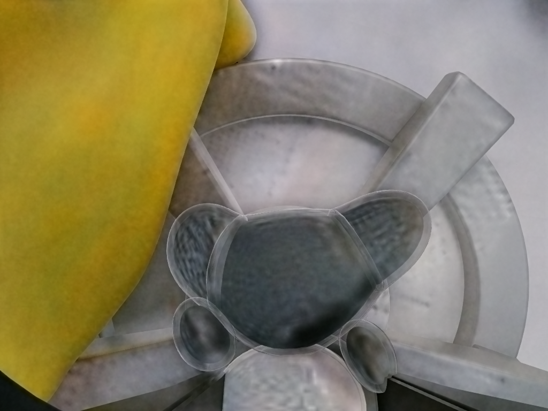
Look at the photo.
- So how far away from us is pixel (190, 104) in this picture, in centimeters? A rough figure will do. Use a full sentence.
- From the lens, pixel (190, 104) is about 9 centimeters away.
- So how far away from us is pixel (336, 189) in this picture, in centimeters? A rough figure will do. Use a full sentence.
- From the lens, pixel (336, 189) is about 13 centimeters away.
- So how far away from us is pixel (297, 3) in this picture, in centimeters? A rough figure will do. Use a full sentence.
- From the lens, pixel (297, 3) is about 12 centimeters away.
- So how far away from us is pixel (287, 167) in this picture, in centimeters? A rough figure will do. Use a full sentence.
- From the lens, pixel (287, 167) is about 13 centimeters away.
